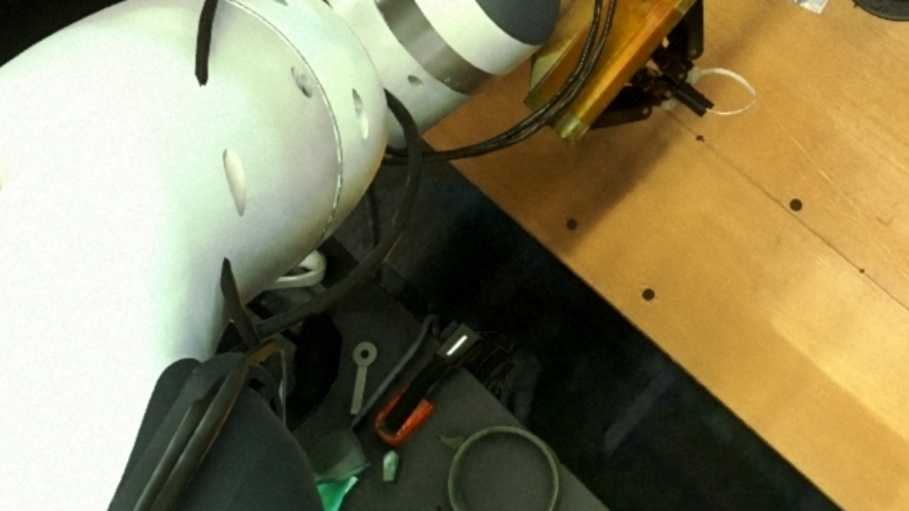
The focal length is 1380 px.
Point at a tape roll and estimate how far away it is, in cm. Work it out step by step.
Pixel: (558, 493)
Endpoints: (449, 492), (563, 475)
Size in pixels = sqrt((563 - 449)^2 + (492 - 475)^2) = 115 px
True size ≈ 8.5 cm
Distance = focal length * true size / size in pixels = 1380 * 8.5 / 115 = 102.0 cm
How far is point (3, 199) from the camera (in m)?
0.376
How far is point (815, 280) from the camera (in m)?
1.037
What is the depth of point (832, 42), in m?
1.085
